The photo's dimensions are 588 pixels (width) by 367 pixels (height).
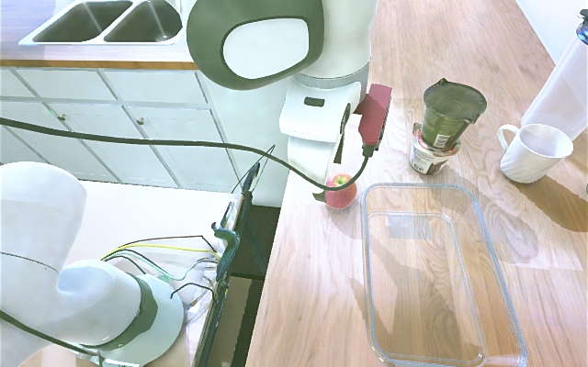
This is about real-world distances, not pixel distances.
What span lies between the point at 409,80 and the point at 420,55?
129mm

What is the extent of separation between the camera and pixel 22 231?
0.960ft

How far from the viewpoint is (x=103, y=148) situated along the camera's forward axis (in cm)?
145.0

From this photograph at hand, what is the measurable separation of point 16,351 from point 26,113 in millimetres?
1511

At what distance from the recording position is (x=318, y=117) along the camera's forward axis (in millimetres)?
285

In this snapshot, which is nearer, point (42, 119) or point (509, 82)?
point (509, 82)

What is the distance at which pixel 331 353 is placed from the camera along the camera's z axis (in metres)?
0.418

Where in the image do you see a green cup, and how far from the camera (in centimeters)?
[459,111], 46.4 centimeters

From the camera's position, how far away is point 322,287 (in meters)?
0.474

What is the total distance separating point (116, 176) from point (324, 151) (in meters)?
1.748

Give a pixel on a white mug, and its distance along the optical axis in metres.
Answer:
(534, 139), 0.550 metres

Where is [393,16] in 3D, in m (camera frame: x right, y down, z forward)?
(0.346, -0.583, 0.994)

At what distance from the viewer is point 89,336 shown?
394 mm

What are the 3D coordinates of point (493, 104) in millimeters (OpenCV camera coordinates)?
(485, -193, 694)

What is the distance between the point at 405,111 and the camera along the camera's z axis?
2.316ft

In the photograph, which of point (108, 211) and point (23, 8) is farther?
point (23, 8)

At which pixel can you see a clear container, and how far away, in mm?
[422, 228], 517 mm

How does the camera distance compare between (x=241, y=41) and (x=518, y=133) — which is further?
(x=518, y=133)

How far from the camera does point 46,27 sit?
3.940 ft

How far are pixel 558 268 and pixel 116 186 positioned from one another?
0.998 m

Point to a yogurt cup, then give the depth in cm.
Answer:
[429,157], 54.1 cm
